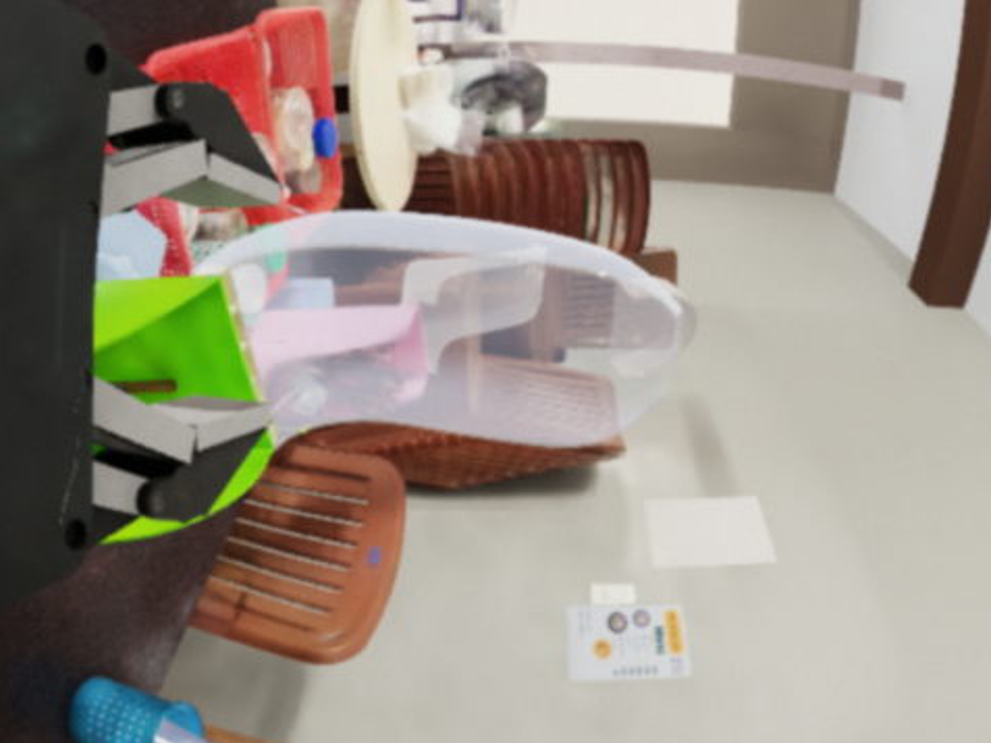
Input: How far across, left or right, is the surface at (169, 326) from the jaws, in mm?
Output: About 85 millimeters to the left.
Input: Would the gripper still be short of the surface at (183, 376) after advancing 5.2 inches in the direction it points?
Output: No.
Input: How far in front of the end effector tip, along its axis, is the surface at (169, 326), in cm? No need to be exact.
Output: 7 centimeters from the fingertips.
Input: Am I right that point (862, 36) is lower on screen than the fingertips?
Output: No.
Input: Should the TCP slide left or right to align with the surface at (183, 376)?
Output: Left!
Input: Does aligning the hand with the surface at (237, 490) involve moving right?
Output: No.
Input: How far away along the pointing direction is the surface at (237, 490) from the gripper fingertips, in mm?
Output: 91 millimeters forward.
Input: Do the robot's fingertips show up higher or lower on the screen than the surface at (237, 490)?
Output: The robot's fingertips are higher in the picture.
